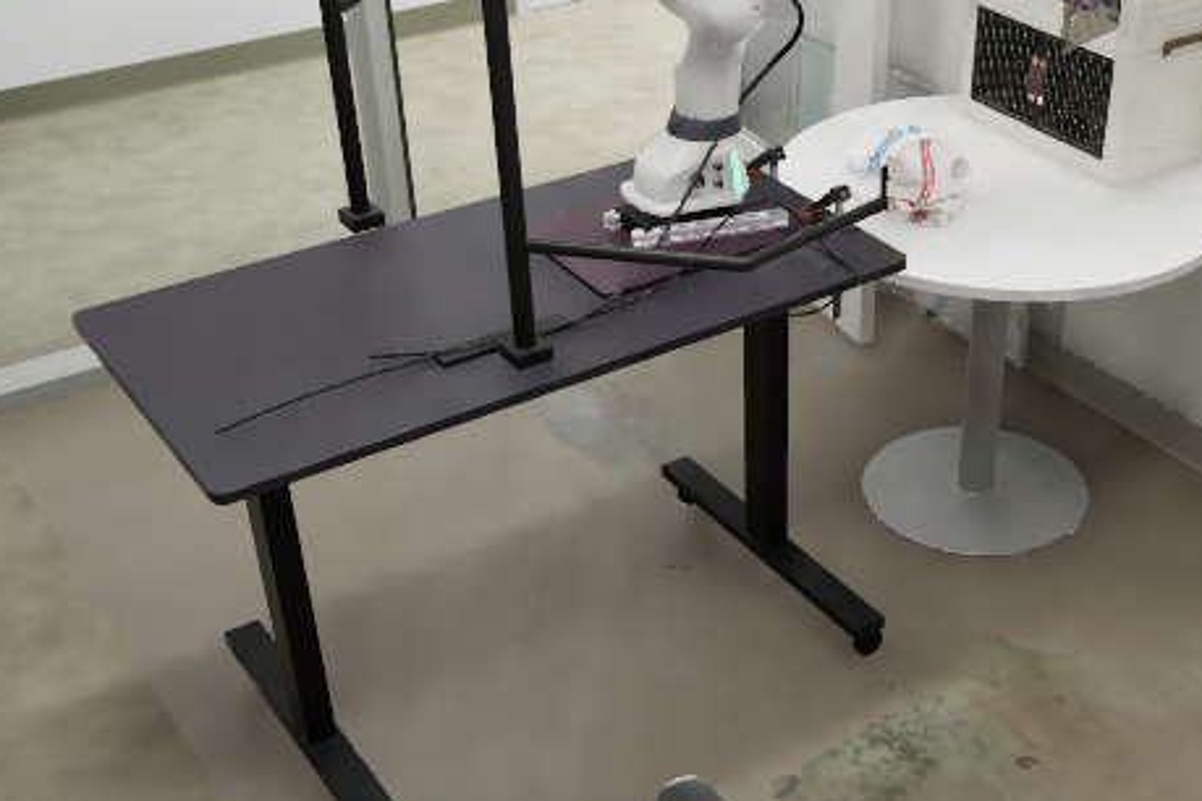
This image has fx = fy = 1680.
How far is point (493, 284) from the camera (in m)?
2.720
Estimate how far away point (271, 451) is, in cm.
230.3
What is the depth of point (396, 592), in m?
3.361
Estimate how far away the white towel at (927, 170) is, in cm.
316.9
